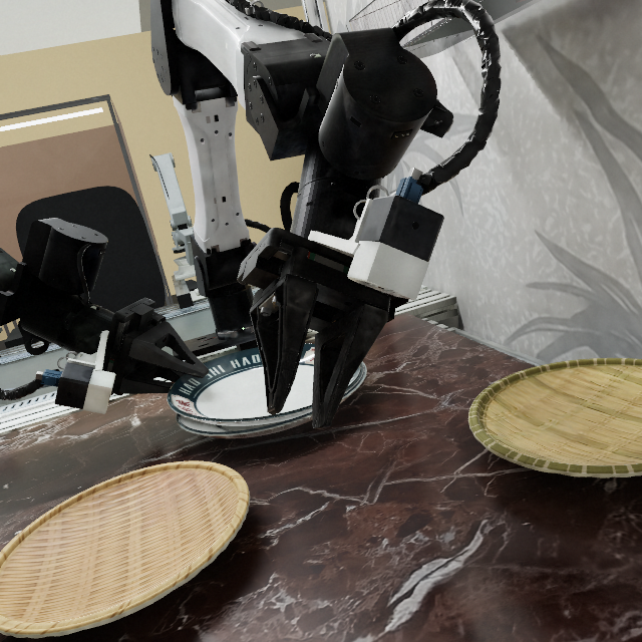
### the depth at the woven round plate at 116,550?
Around 39.8 centimeters.

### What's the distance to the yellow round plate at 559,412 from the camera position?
44.3 centimeters.

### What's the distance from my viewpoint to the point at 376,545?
I'd estimate 35.4 centimeters.

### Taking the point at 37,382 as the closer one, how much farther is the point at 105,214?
The gap is 167.8 centimeters.

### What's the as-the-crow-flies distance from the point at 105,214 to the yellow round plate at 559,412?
About 210.3 centimeters apart.

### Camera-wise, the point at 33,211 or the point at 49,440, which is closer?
I'd say the point at 49,440.

